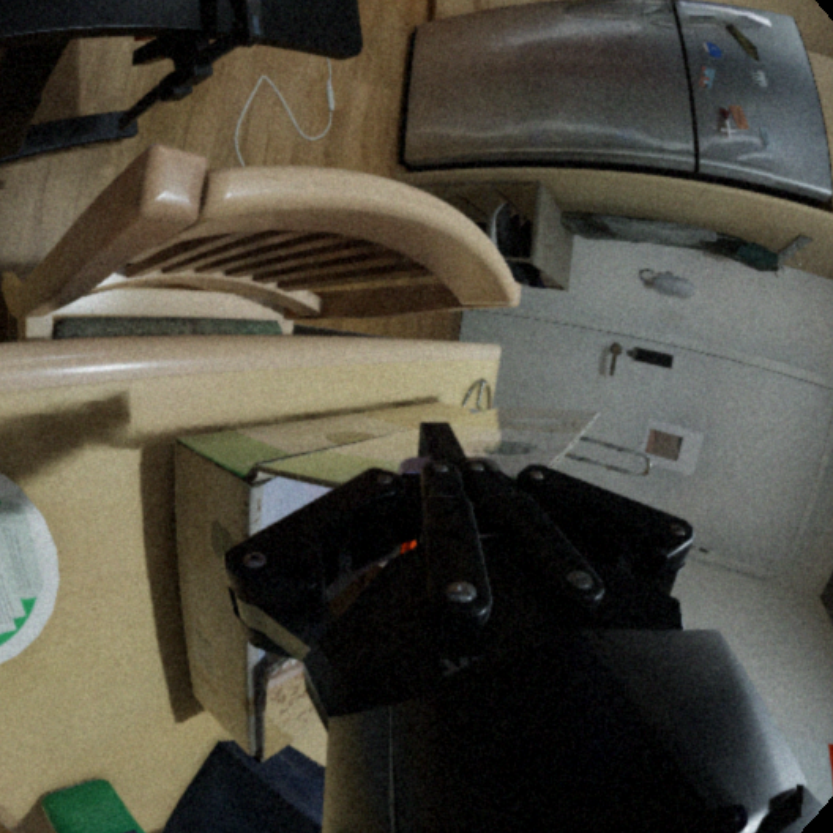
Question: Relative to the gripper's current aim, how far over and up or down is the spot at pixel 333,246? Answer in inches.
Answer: Approximately 2.1 inches to the left and 3.2 inches up.

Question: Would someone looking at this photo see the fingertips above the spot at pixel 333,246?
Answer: No.

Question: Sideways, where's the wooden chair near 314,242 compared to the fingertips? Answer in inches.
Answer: 2.6 inches to the left to line up with the wooden chair near 314,242.

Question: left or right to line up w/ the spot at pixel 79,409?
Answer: Easy: left.

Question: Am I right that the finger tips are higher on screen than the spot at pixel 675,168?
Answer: No.

